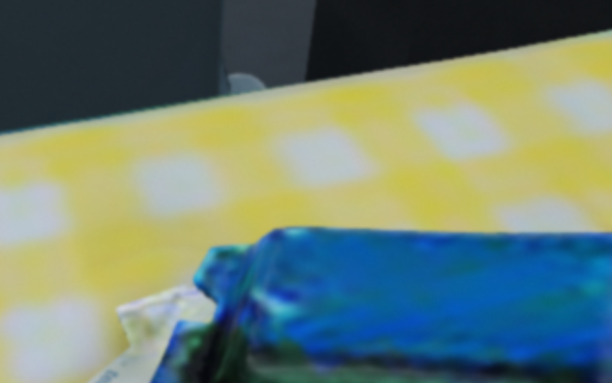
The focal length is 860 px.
| the blue small packet at pixel 436,344 distance from lens | 17.0 cm |
| farther one between the spot at 478,88 and the spot at 300,365 | the spot at 478,88 |
| depth to the spot at 337,231 | 18.8 cm |
| the spot at 66,129 camera range | 30.1 cm |
| the spot at 131,188–the blue small packet at pixel 436,344 distance | 14.1 cm |
| the spot at 356,103/the spot at 110,227 closer to camera | the spot at 110,227 |
